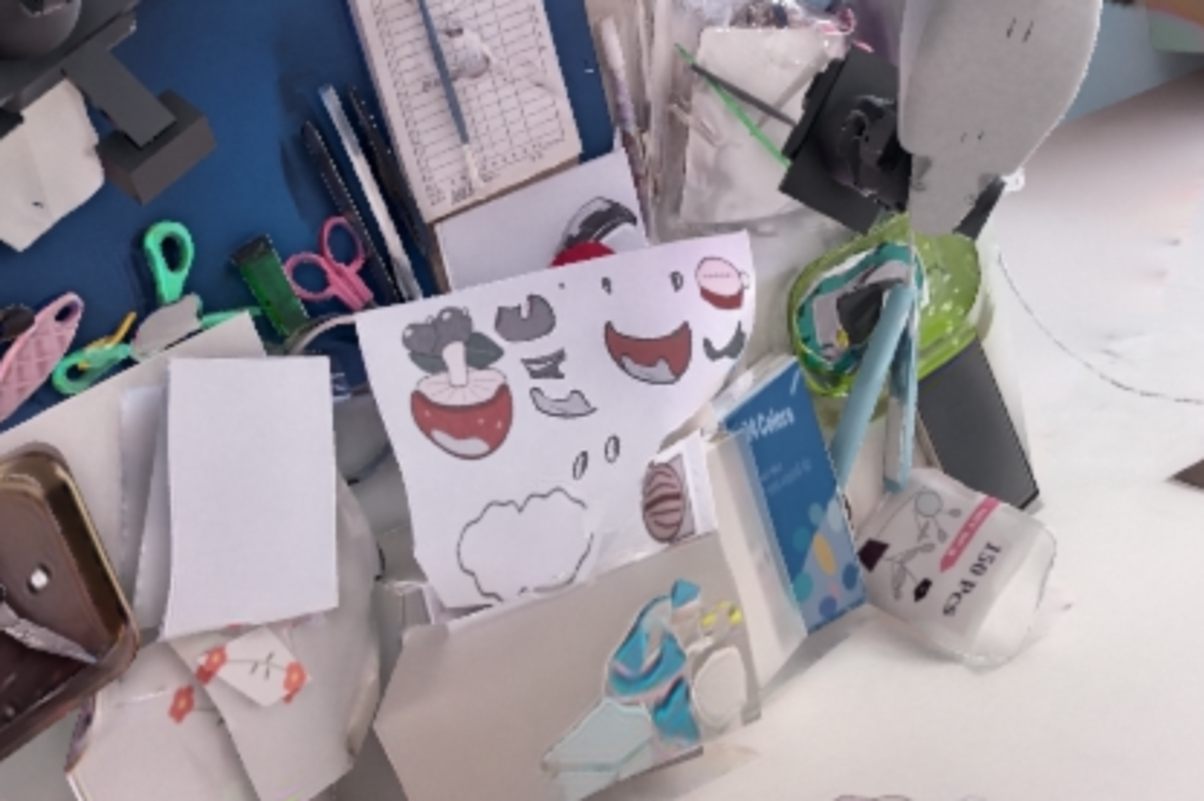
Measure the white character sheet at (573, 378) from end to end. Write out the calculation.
True size ≈ 17.4 cm
Opposite edges: (548, 269), (611, 543)
Size in the image = √((611 − 548)² + (543 − 269)²) = 281 px
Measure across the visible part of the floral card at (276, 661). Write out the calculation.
True size ≈ 11.4 cm
Opposite edges: (212, 699), (375, 604)
Size in the image = √((375 − 212)² + (699 − 604)²) = 189 px
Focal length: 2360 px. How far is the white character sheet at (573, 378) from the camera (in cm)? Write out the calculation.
Distance = focal length × true size ÷ size in the image = 2360 × 17.4 ÷ 281 = 146.1 cm
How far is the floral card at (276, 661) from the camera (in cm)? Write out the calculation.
Distance = focal length × true size ÷ size in the image = 2360 × 11.4 ÷ 189 = 142.3 cm
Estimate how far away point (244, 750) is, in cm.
134.5
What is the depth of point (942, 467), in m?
1.759
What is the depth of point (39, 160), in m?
1.298
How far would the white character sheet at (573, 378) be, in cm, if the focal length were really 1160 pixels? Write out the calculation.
Distance = focal length × true size ÷ size in the image = 1160 × 17.4 ÷ 281 = 71.8 cm
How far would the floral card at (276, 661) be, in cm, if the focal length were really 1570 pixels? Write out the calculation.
Distance = focal length × true size ÷ size in the image = 1570 × 11.4 ÷ 189 = 94.7 cm
